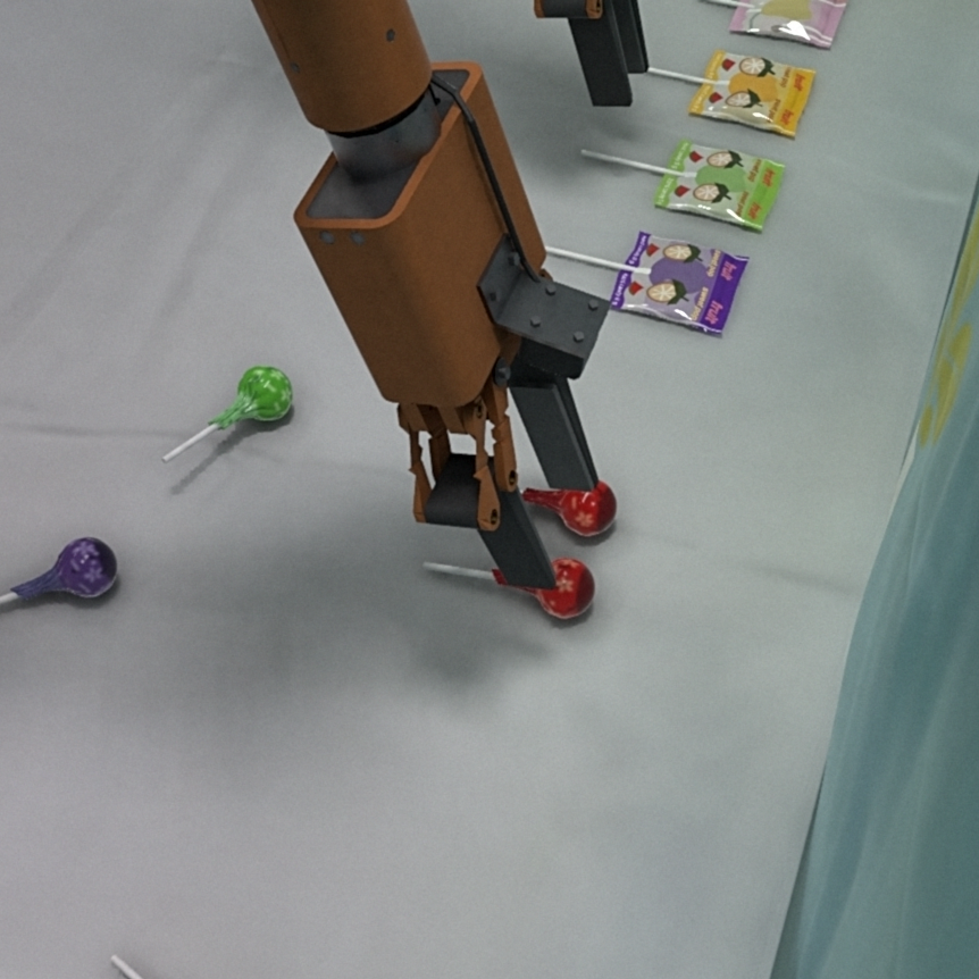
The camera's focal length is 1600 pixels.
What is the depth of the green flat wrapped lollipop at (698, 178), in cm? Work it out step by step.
Actual size ≈ 10.9 cm
Opposite edges: (581, 150), (775, 197)
Size in pixels = √((775 - 581)² + (197 - 150)²) = 200 px
Depth = focal length × actual size / size in pixels = 1600 × 10.9 / 200 = 87.2 cm
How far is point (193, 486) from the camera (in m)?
0.749
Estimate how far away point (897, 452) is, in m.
0.765
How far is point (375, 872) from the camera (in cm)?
64.1
